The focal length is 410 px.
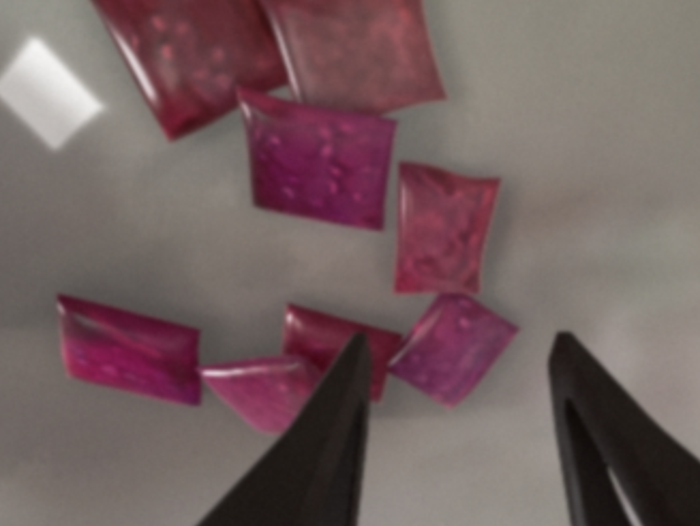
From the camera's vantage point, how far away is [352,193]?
0.132m

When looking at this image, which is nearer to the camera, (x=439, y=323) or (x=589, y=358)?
(x=589, y=358)

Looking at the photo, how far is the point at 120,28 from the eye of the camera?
13.4cm

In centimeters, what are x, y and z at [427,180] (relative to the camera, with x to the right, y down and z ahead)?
(2.8, -2.7, 13.0)

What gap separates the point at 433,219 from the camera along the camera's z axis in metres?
0.132

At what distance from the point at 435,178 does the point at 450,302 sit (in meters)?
0.045

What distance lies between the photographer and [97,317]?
0.175 metres

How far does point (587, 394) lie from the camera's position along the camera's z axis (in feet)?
0.229

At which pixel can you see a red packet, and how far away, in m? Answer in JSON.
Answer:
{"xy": [427, 221], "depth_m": 0.133}

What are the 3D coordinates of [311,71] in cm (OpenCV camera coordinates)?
(-0.8, -5.6, 12.7)

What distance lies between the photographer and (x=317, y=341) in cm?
16.0

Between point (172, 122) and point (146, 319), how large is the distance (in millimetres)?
77

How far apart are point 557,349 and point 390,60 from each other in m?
0.092

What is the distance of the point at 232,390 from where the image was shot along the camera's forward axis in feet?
0.561

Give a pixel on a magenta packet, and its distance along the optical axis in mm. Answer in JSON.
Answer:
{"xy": [328, 163], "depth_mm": 127}

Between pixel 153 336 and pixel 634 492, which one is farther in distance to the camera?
pixel 153 336

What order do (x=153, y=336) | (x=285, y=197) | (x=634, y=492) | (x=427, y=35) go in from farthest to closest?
1. (x=153, y=336)
2. (x=285, y=197)
3. (x=427, y=35)
4. (x=634, y=492)

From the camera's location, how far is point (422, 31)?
117 millimetres

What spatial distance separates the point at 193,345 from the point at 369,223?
88 mm
